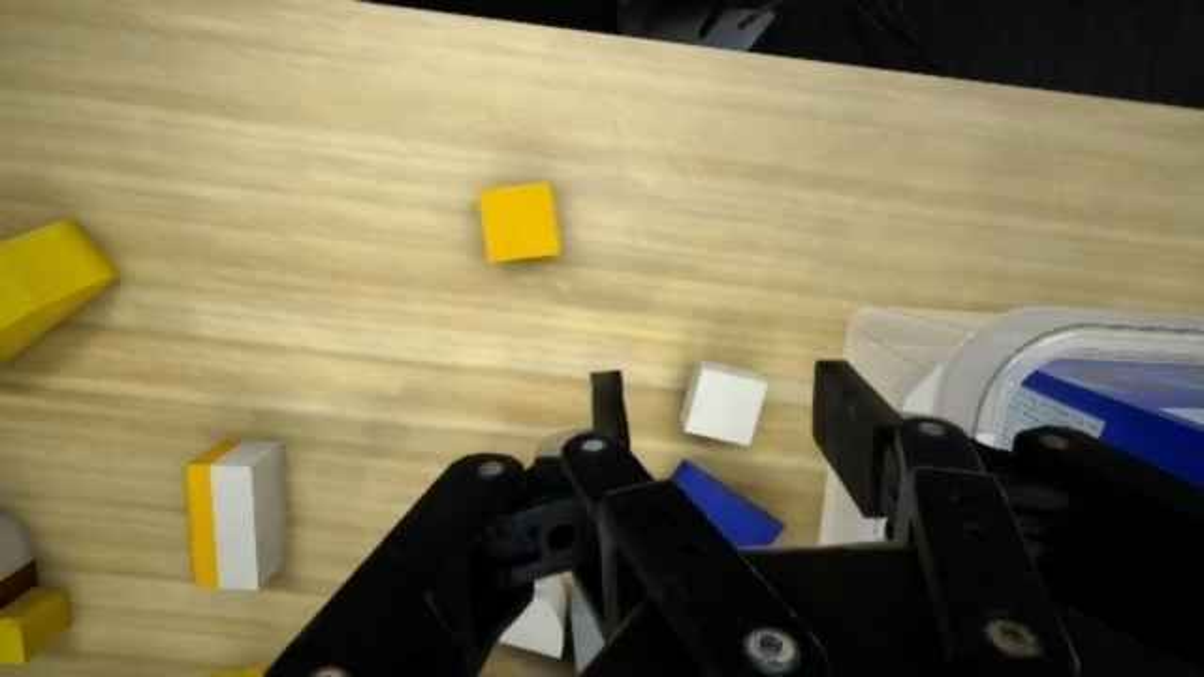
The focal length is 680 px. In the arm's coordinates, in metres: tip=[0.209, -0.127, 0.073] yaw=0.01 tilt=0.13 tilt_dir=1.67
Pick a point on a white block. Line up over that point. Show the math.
White block: pixel (717, 392)
Spot straight below the gripper: (658, 296)
Error right in the image: about 0.026 m
Error up in the image: about -0.042 m
Image right, in the arm's axes = (cos(yaw), sin(yaw)) = (cos(0.01), sin(0.01)) = (1.000, 0.010)
Image up, in the arm's axes = (-sin(yaw), cos(yaw)) = (-0.010, 1.000)
Move = error right * image right + error up * image up = 0.026 * (1.000, 0.010) + (-0.042) * (-0.010, 1.000) = (0.026, -0.042) m
Goal = tip + move = (0.209, -0.127) + (0.026, -0.042) = (0.235, -0.169) m
Distance to move = sqrt(0.026^2 + (-0.042)^2) = 0.049 m
Lined up before moving (within 0.02 m)? 0.049 >= 0.02, so no
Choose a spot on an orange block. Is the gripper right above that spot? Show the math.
Orange block: pixel (525, 219)
Spot straight below the gripper: (658, 296)
Error right in the image: about -0.060 m
Error up in the image: about 0.041 m
Image right, in the arm's axes = (cos(yaw), sin(yaw)) = (cos(0.01), sin(0.01)) = (1.000, 0.010)
Image up, in the arm's axes = (-sin(yaw), cos(yaw)) = (-0.010, 1.000)
Move = error right * image right + error up * image up = -0.060 * (1.000, 0.010) + 0.041 * (-0.010, 1.000) = (-0.060, 0.040) m
Goal = tip + move = (0.209, -0.127) + (-0.060, 0.040) = (0.149, -0.087) m
Distance to move = sqrt((-0.060)^2 + 0.040^2) = 0.072 m
Lined up (within 0.02 m)? 0.072 >= 0.02, so no
